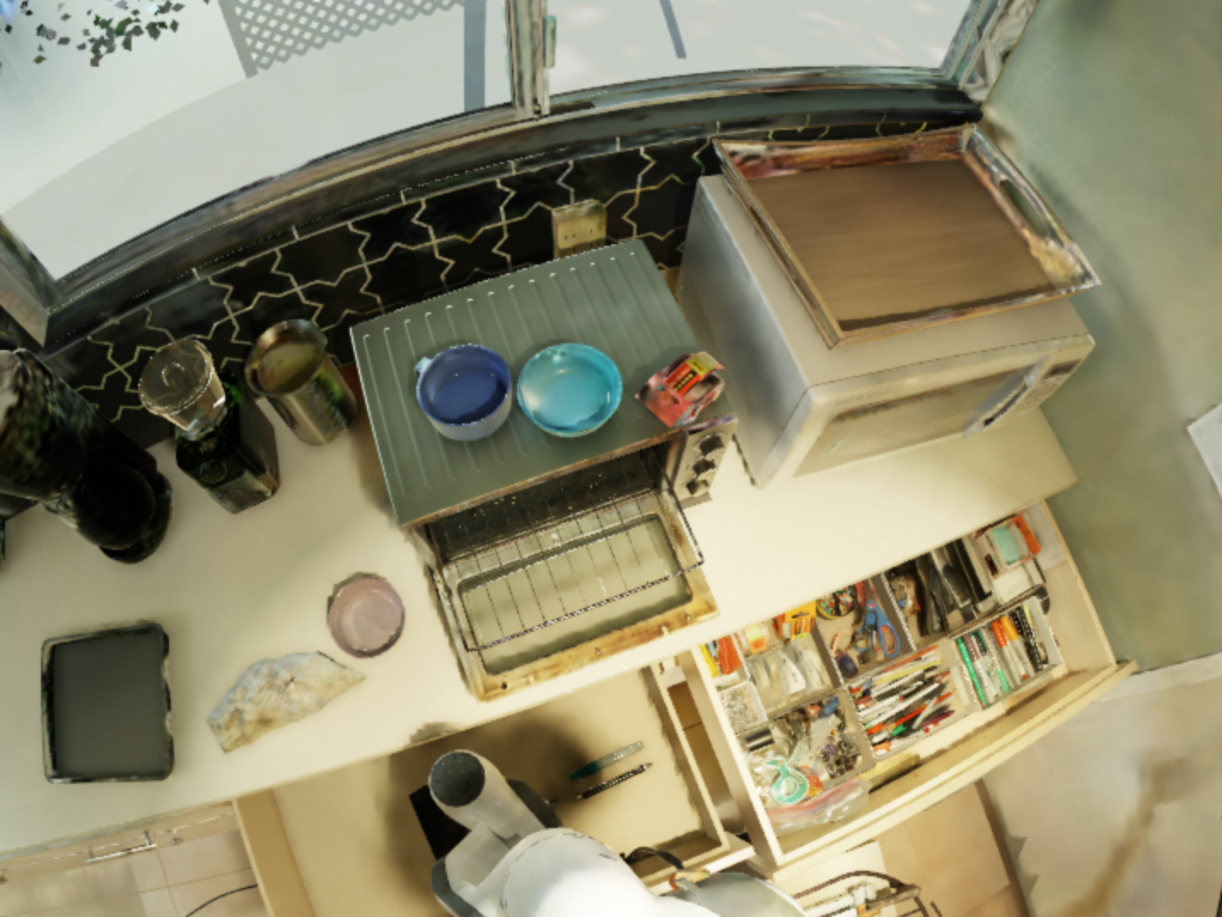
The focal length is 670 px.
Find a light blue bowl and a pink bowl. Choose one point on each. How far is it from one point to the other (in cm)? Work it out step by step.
Light blue bowl: at (584, 391), depth ≈ 77.4 cm
Pink bowl: at (371, 613), depth ≈ 91.9 cm
Difference in the image plane ≈ 43.5 cm
Depth difference = 91.9 - 77.4 = 14.5 cm
Straight-line distance = √(difference in the image plane² + depth difference²) = √(43.5² + 14.5²) = 45.9 cm
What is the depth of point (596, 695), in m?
1.13
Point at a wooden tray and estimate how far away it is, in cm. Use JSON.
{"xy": [888, 245], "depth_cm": 83.7}
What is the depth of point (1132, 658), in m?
1.07
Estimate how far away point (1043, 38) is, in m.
0.75
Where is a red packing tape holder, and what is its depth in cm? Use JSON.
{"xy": [678, 402], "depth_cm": 75.3}
